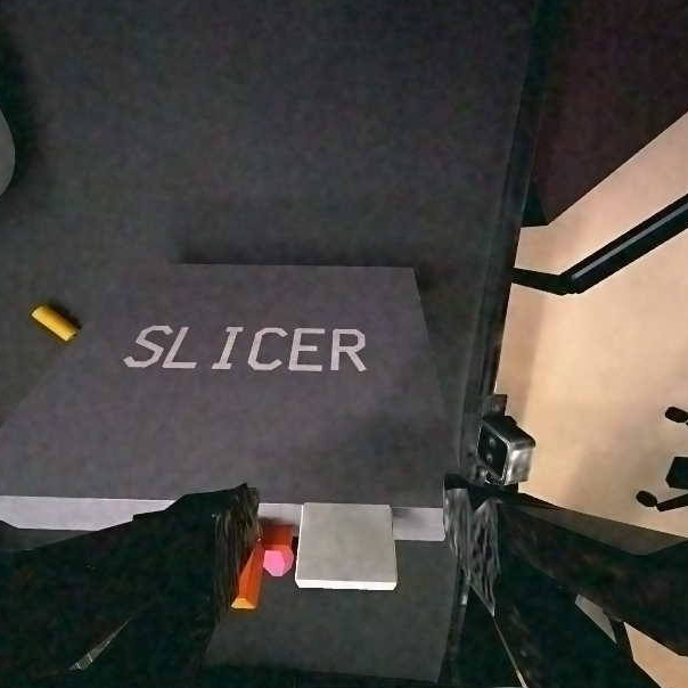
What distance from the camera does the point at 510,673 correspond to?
2.219 ft

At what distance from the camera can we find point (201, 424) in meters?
0.16

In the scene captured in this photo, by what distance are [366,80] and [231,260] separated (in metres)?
0.17

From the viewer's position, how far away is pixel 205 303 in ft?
0.73

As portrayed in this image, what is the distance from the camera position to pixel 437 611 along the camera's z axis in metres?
0.42

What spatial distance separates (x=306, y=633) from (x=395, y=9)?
663mm

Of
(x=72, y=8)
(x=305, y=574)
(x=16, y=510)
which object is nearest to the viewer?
(x=305, y=574)

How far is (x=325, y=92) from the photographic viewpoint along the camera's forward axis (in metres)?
0.26

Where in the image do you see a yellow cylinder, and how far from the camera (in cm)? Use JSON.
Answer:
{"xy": [43, 313], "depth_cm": 29.7}

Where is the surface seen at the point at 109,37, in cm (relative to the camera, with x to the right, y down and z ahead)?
(-17.2, -22.3, 25.4)

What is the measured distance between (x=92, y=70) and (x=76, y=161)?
0.07 meters

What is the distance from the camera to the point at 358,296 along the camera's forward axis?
230mm

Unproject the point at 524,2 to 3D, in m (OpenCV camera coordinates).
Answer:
(0.125, -0.236, 0.248)

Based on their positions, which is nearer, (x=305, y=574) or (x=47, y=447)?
(x=305, y=574)

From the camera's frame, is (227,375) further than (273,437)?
Yes

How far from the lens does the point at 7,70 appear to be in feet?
0.85

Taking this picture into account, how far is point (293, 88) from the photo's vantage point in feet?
0.86

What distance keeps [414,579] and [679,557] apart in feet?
1.52
